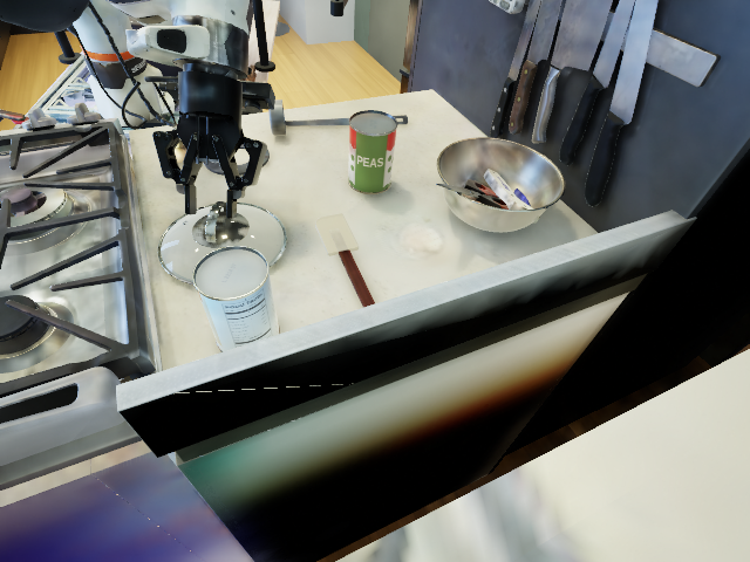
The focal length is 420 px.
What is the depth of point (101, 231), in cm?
65.3
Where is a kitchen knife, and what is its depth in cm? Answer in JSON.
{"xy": [587, 102], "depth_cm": 62.2}
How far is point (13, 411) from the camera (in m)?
0.373
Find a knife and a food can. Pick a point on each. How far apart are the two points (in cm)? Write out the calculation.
Knife: pixel (643, 7), depth ≈ 52.3 cm
Food can: pixel (375, 131), depth ≈ 64.6 cm
Difference across the image ≈ 35.0 cm
Depth difference = 64.6 − 52.3 = 12.3 cm
Total distance = √(difference across the image² + depth difference²) = √(35.0² + 12.3²) = 37.1 cm
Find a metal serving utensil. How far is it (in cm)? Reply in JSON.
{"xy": [275, 117], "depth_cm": 77.6}
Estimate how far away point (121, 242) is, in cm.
53.6
